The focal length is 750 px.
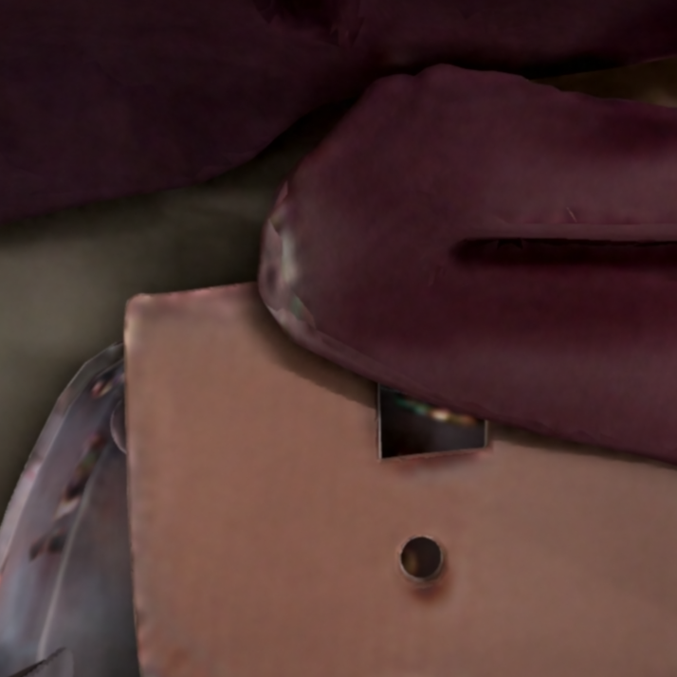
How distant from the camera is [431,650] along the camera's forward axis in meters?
0.092

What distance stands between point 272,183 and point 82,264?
0.112 ft

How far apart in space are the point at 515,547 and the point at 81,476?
67 mm

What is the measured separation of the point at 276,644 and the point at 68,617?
0.154 ft

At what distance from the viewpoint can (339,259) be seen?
0.279ft

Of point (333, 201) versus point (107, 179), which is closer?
point (333, 201)

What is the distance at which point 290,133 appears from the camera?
125mm

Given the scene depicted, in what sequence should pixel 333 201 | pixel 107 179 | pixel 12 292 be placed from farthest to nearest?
pixel 12 292, pixel 107 179, pixel 333 201

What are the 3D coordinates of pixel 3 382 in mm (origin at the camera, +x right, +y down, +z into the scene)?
(-55, 7, 128)

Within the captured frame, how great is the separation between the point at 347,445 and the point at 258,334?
18 millimetres

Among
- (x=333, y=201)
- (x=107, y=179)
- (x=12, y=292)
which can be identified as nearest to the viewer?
(x=333, y=201)

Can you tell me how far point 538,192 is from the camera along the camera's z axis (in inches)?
3.08

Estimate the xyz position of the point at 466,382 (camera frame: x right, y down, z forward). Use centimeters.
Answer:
(1.5, 0.5, 8.6)

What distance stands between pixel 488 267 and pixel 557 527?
0.033 metres

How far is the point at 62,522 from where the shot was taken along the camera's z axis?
0.120 m

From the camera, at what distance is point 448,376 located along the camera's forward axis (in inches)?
3.36

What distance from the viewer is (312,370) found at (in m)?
0.095

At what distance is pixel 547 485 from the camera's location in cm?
9.2

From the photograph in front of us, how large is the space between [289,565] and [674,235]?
59mm

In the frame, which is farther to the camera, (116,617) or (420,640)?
(116,617)

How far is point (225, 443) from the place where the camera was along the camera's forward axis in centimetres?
9.4

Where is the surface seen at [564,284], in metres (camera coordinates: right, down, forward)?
(0.027, -0.006, 0.089)

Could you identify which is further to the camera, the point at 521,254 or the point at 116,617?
the point at 116,617
